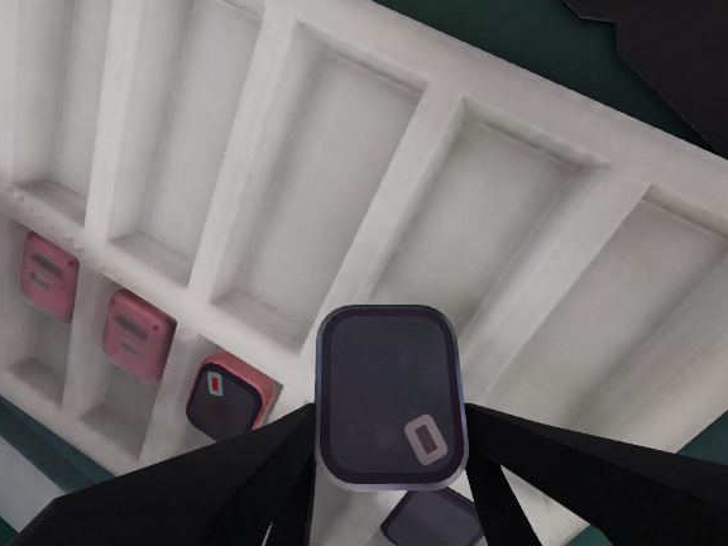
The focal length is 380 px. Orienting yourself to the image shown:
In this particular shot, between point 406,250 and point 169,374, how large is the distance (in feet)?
0.45

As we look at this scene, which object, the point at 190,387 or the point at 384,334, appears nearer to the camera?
the point at 384,334

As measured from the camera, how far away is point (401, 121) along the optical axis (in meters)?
0.15

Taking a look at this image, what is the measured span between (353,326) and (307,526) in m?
0.05

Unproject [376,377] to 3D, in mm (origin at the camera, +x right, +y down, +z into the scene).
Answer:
(3, 29, 106)

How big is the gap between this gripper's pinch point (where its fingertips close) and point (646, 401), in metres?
0.10

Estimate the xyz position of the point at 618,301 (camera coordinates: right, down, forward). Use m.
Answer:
(0.098, 0.011, 0.152)

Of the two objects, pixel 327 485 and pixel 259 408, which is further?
pixel 327 485

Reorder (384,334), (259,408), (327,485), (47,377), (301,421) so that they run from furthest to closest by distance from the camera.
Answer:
(47,377) → (327,485) → (259,408) → (384,334) → (301,421)

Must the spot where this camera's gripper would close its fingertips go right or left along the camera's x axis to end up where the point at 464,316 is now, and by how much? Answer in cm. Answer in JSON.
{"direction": "right", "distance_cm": 3.7}

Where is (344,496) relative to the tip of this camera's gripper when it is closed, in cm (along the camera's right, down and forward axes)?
(-1.8, 8.2, 10.5)

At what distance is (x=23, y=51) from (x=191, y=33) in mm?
77

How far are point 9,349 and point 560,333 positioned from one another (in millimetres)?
316

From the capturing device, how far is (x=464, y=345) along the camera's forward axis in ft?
0.53

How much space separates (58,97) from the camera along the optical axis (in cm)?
18.7

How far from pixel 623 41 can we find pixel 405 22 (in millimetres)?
74

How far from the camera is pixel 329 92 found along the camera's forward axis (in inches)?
6.14

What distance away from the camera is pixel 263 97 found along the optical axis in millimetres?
137

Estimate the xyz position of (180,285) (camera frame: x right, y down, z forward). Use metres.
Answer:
(-0.087, 0.006, 0.177)

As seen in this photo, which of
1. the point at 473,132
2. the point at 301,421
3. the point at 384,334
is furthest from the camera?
the point at 473,132

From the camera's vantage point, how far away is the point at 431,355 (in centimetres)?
10.9

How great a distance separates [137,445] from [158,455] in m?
0.03

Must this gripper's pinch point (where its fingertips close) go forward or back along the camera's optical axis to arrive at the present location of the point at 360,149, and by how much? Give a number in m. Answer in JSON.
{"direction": "forward", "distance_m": 0.049}

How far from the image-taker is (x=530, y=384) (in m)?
0.17

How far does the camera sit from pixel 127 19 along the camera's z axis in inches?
5.58

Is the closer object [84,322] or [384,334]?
[384,334]

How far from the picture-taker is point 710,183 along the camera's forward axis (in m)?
0.11
